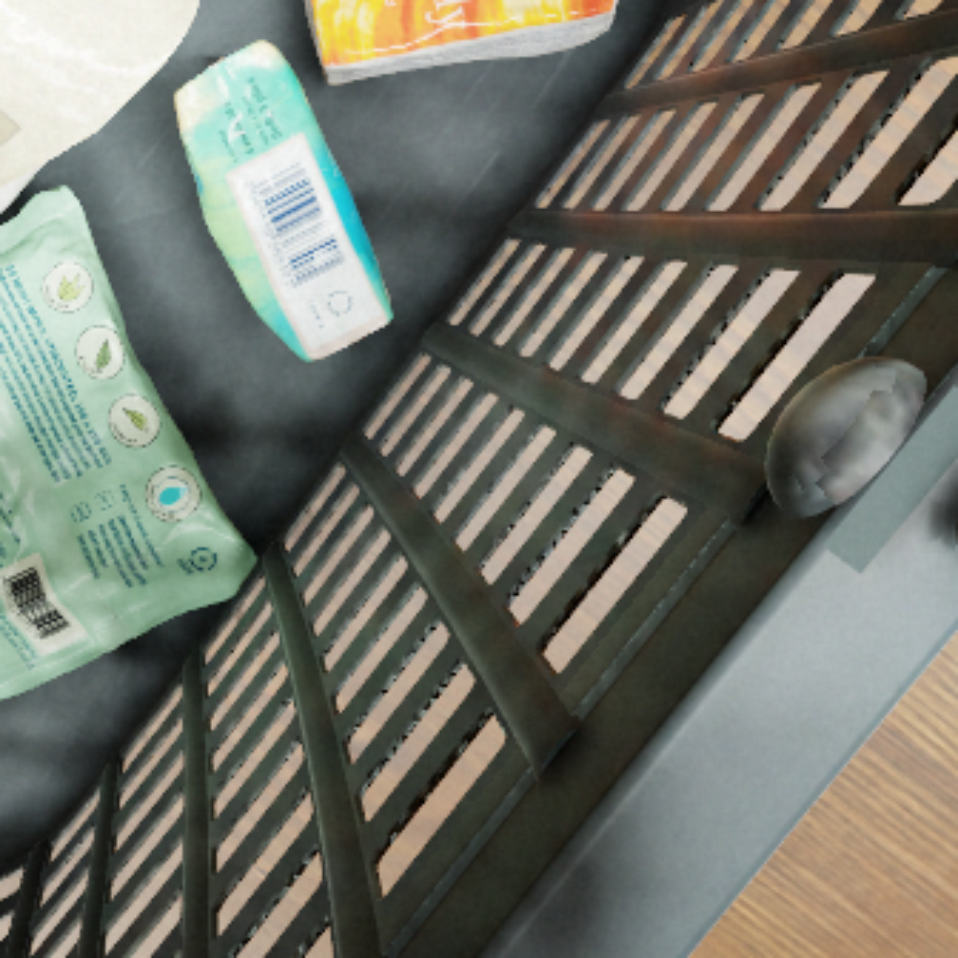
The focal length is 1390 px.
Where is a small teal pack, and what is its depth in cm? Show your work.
Position in the image: (232, 115)
Opposite edges: (211, 63), (343, 347)
Span in the image = sqrt((343 - 211)**2 + (347 - 63)**2) = 313 px
Physical span ~ 7.2 cm
Depth = focal length * physical span / span in the image = 1390 * 7.2 / 313 = 32.0 cm
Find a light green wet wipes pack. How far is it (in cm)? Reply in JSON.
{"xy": [55, 497], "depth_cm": 36.5}
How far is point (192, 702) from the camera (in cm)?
33.8
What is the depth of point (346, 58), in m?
0.338
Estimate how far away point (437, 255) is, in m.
0.375
